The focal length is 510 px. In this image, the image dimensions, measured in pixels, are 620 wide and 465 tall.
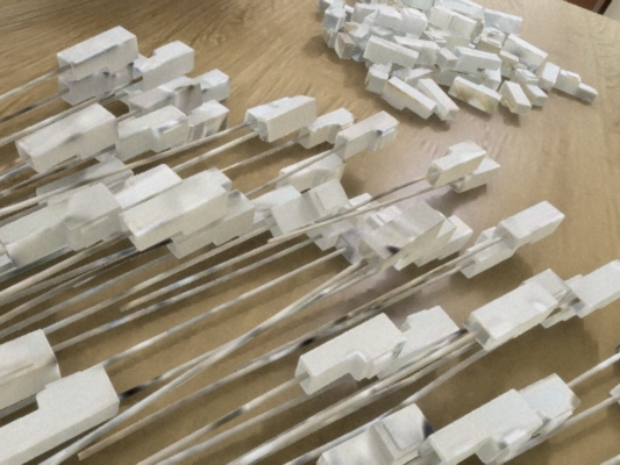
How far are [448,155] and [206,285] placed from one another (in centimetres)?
10.4

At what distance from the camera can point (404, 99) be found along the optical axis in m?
0.244

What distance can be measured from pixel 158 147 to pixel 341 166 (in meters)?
0.064

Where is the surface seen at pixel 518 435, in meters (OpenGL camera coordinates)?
(0.044, -0.043, -0.108)

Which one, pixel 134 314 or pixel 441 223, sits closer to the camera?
pixel 134 314

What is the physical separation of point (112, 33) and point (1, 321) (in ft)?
0.357

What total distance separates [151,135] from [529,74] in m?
0.236

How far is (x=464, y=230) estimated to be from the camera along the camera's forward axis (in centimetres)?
17.4

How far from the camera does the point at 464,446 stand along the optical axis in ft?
0.343

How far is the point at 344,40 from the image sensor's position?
0.270 m

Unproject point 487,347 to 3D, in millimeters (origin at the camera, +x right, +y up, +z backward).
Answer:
(45, -29, -129)

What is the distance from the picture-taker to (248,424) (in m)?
0.111

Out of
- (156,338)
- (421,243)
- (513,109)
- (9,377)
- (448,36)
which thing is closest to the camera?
(9,377)

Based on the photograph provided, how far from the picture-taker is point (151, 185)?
0.138 meters

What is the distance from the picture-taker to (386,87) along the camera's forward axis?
0.246m

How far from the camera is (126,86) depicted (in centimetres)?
17.8

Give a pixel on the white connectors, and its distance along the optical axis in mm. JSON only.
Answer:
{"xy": [355, 229], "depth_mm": 164}

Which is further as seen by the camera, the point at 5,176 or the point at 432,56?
the point at 432,56
